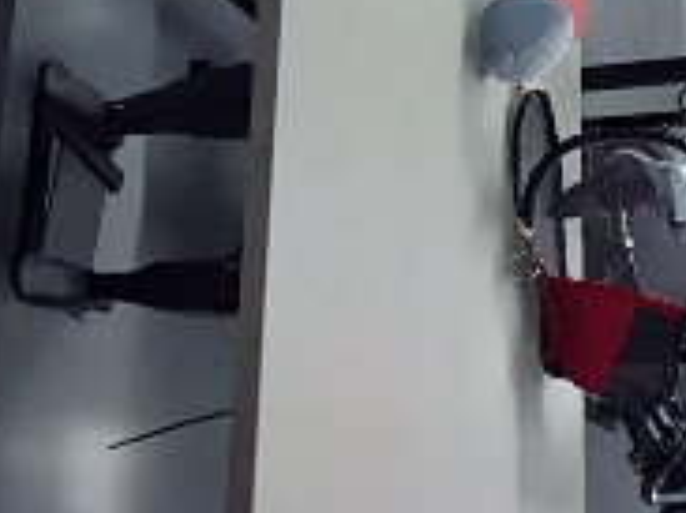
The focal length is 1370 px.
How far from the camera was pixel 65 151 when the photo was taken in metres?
1.965

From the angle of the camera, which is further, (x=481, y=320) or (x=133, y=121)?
(x=133, y=121)

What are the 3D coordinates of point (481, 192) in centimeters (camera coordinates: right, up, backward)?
(11.8, 5.5, -119.3)

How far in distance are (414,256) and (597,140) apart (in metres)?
0.265

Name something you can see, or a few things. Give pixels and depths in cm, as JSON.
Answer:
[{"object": "black table tennis paddle case", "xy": [639, 275], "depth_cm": 126.8}]

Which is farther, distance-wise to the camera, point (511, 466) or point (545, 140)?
point (545, 140)

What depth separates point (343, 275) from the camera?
886 millimetres

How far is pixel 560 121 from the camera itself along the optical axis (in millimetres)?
1489

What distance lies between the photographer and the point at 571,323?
4.346 ft

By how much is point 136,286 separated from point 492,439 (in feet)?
2.514

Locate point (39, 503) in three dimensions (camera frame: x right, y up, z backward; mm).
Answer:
(-418, -341, -1888)

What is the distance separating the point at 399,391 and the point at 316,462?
0.507ft

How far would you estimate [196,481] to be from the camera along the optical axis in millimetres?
2319

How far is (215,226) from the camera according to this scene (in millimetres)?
2419

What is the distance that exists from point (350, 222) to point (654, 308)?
45.9cm

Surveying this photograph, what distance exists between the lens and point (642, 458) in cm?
133.9

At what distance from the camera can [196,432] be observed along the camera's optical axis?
232.5 cm

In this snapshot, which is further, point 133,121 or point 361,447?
point 133,121
